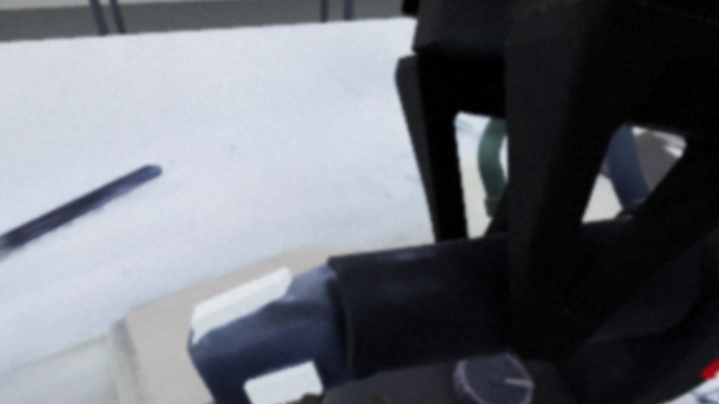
Q: At what distance from the camera does the spot at pixel (685, 172) appear?
A: About 103 mm.
Q: The spot at pixel (39, 181) is how far from the camera?
A: About 321 mm.
Q: What's the front-to-back distance from the spot at pixel (562, 166) to the spot at pixel (445, 376), relative to the camera?
A: About 83 mm.
Q: how far the spot at pixel (593, 145) from the spot at pixel (631, 97)
A: About 9 mm.
Q: Range to the spot at pixel (593, 145)?
A: About 80 mm.
Q: How far away does the spot at pixel (654, 179) sit from the point where this was shot?
A: About 388 mm.
Q: Can you tell if the spot at pixel (631, 97) is more than 40 mm away from the camera?
A: Yes.
